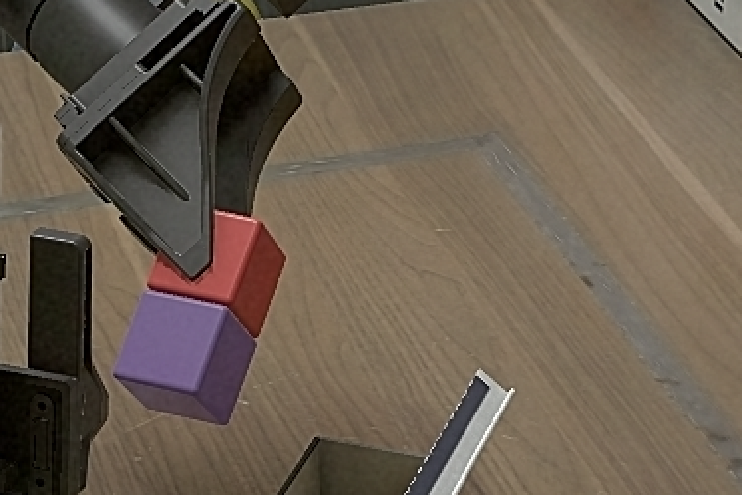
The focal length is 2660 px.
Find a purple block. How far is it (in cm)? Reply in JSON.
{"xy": [203, 368], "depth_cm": 111.4}
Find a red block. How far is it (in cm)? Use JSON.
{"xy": [239, 239], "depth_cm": 113.2}
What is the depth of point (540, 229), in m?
1.571
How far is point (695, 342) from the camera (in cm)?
146.5
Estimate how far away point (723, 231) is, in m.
1.572
